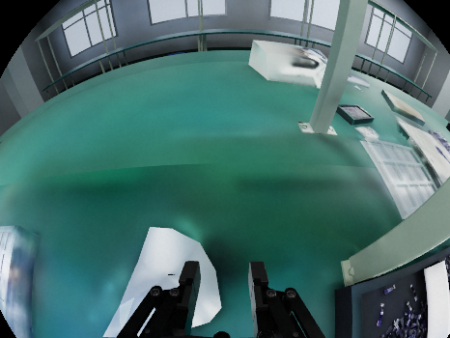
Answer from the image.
1. What horizontal-and-vertical displacement aligns the gripper with pixel <115, 306>?
Left 5.7 inches, down 4.3 inches
2. how far in front of the tool tip is pixel <115, 306>, along the approach
Around 1.0 inches
3. In the wrist camera image, what side-to-side and up-down translation aligns the tool tip with pixel <272, 190>?
Right 2.6 inches, up 0.0 inches
